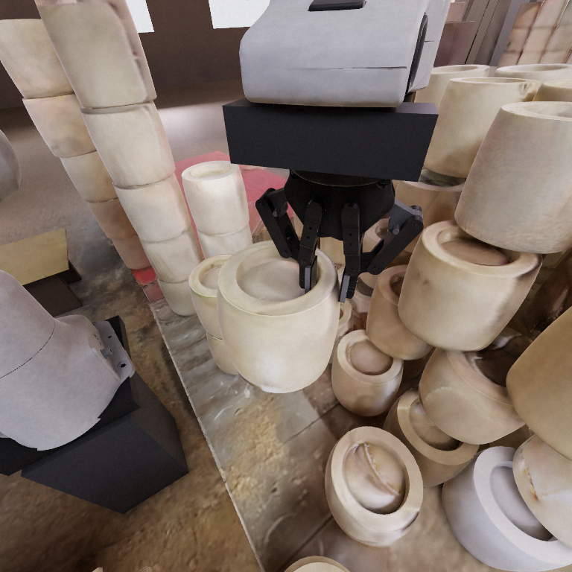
[request] Find the distance between pixel 110,32 and the camera.
[reply] 40.9 centimetres.
[request] For this image, is the camera closer to pixel 430,404 or not, when compared with pixel 391,377?
[reply] Yep.
[request] When you look at this photo, can you tell me which of the two, pixel 558,92 or pixel 171,311, is positioned farther away from the camera that took it?
[reply] Pixel 171,311.
[request] Find the distance between pixel 516,84 and the camera.
[reply] 38.6 centimetres.
[request] Based on this photo, what's the distance between pixel 558,92 and pixel 485,261?
[reply] 22.6 centimetres.
[request] Say how far pixel 430,404 is from pixel 171,311.
[reply] 71.5 centimetres.
[request] the depth at pixel 485,261?
[reply] 33.6 centimetres.
[request] Q: distance between pixel 391,377 and pixel 516,84?
[reply] 48.4 centimetres.
